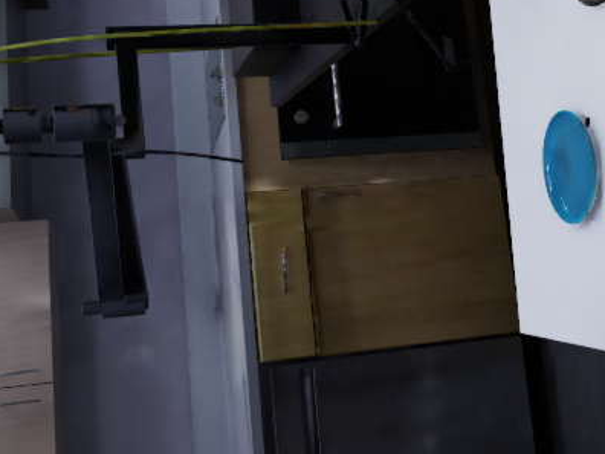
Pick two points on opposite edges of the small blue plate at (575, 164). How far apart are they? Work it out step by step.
Physical size ≈ 9.8 cm
Edges: (564, 110), (576, 222)
Size in pixels = √((576 - 564)² + (222 - 110)²) = 113 px
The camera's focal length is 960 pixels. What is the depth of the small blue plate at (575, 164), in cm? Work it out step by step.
Depth = focal length × physical size / size in pixels = 960 × 9.8 / 113 = 83.3 cm
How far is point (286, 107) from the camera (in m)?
2.684
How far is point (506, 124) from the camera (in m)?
0.985
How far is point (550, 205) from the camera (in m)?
0.892
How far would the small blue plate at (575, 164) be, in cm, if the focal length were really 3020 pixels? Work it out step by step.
Depth = focal length × physical size / size in pixels = 3020 × 9.8 / 113 = 261.9 cm
